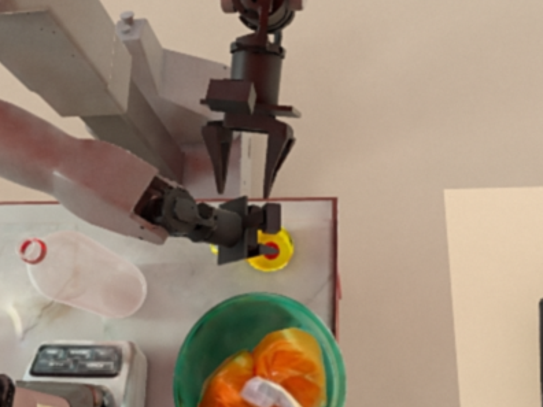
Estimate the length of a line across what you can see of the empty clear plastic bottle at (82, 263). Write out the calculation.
Physical span ≈ 10.1 cm
Endpoints: (69, 305), (91, 238)
Span in the image = √((91 − 69)² + (305 − 238)²) = 71 px
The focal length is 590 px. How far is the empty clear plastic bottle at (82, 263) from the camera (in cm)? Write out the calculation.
Distance from the camera = focal length × physical span ÷ span in the image = 590 × 10.1 ÷ 71 = 83.9 cm
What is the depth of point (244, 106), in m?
0.565
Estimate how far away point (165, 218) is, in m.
0.820
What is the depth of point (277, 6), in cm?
62.5
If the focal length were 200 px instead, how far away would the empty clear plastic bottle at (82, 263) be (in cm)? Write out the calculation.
Distance from the camera = focal length × physical span ÷ span in the image = 200 × 10.1 ÷ 71 = 28.5 cm
